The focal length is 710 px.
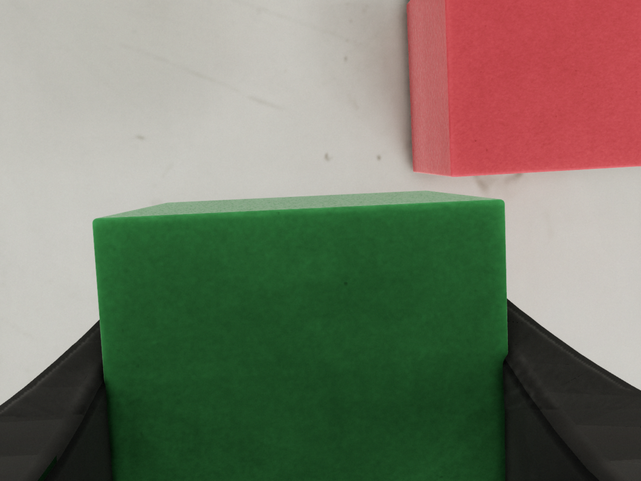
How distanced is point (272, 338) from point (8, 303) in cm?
15.7

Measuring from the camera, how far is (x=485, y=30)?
0.17 meters

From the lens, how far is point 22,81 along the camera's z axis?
0.21 metres

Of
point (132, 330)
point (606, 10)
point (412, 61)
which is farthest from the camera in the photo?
point (412, 61)

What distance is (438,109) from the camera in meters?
0.18

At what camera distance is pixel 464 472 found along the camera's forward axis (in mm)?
90

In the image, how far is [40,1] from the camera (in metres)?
0.21

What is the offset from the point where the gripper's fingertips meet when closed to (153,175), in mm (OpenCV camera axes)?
(-48, -36, 93)

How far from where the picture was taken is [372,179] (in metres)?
0.22

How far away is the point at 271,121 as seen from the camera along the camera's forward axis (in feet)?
0.70

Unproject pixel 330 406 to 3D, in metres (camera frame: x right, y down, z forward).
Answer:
(0.001, 0.020, 0.088)

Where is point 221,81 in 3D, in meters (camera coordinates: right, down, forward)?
(-0.029, -0.047, 0.212)

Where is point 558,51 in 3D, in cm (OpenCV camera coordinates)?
(5.6, -4.4, 16.7)

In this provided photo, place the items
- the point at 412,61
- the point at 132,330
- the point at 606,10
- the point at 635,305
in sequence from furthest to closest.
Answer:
the point at 635,305 → the point at 412,61 → the point at 606,10 → the point at 132,330

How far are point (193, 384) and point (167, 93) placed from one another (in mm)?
142

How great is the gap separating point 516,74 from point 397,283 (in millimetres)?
98

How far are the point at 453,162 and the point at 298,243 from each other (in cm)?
9.1

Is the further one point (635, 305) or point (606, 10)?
point (635, 305)

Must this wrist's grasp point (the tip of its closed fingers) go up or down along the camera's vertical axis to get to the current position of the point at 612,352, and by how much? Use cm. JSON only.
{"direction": "down", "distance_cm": 2.0}

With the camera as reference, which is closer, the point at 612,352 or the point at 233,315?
the point at 233,315

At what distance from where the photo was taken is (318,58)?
0.700ft

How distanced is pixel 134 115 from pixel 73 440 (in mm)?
152

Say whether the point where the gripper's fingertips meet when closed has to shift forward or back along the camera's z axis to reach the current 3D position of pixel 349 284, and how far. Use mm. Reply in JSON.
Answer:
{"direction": "back", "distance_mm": 35}

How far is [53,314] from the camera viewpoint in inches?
8.58

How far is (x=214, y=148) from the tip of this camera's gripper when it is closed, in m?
0.11

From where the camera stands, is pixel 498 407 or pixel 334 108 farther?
pixel 334 108

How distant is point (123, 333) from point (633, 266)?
186 millimetres
